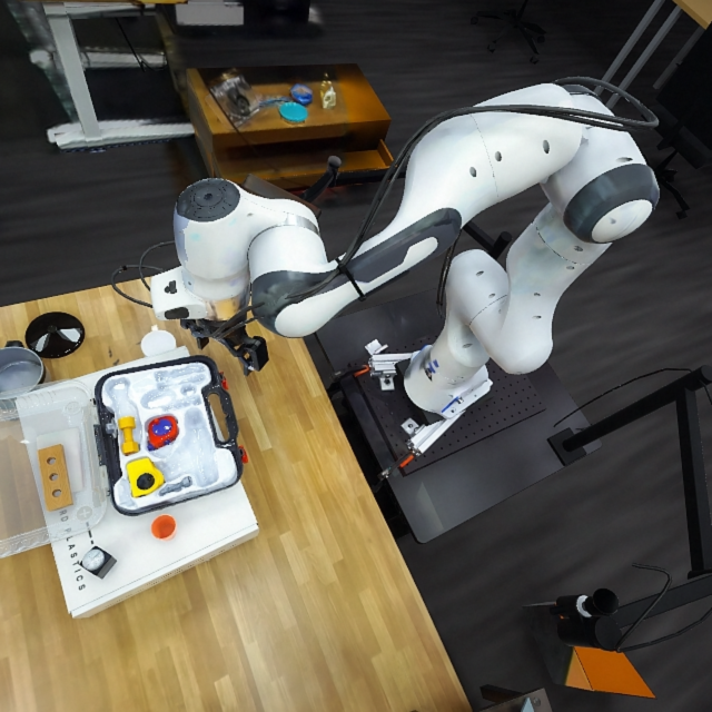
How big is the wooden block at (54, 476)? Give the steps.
True span ≈ 11.6 cm
Edge pixels: (50, 447), (60, 509)
Span in the image = √((60 - 50)² + (509 - 447)²) = 63 px
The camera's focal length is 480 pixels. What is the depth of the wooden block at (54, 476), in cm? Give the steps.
Distance = focal length · true span / span in the image = 480 · 11.6 / 63 = 88.4 cm
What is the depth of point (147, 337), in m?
1.071
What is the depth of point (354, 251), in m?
0.523
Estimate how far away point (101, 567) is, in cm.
77.4
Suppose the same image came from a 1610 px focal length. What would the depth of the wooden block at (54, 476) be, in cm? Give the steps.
Distance = focal length · true span / span in the image = 1610 · 11.6 / 63 = 296.4 cm
